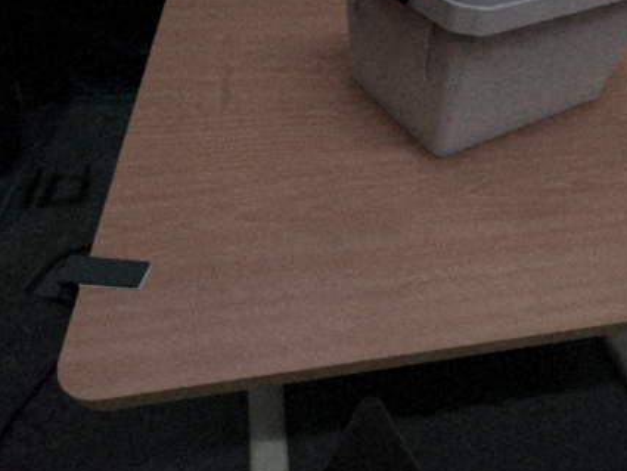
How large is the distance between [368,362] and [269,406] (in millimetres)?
578

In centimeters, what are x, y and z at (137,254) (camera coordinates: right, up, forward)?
(-11.6, -1.3, 31.8)

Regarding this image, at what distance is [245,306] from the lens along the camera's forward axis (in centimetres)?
28.7

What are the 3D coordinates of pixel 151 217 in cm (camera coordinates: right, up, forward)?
(-11.5, 1.3, 34.0)

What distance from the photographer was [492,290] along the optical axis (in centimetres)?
28.3

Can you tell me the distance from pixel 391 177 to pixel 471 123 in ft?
0.261

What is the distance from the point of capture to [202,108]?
0.427 metres

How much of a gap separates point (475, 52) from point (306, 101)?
0.185m

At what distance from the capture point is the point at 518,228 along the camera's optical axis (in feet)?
1.037

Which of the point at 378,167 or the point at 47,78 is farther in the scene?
the point at 47,78

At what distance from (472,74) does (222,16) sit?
36.5cm

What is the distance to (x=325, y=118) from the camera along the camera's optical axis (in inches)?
16.22

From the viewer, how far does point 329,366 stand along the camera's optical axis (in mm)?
259

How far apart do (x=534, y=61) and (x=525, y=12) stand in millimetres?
64

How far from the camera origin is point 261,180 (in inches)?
14.20

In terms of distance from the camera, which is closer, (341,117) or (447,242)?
(447,242)

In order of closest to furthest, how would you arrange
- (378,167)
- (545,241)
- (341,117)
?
(545,241) → (378,167) → (341,117)

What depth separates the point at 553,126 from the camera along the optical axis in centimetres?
39.5

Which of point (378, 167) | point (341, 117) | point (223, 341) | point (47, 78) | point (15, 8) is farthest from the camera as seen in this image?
point (47, 78)

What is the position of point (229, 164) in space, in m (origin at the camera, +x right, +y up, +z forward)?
(-0.067, 0.058, 0.375)

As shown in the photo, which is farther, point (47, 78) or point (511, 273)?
point (47, 78)

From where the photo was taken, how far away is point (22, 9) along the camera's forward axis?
4.213 ft

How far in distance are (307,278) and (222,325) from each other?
0.197ft
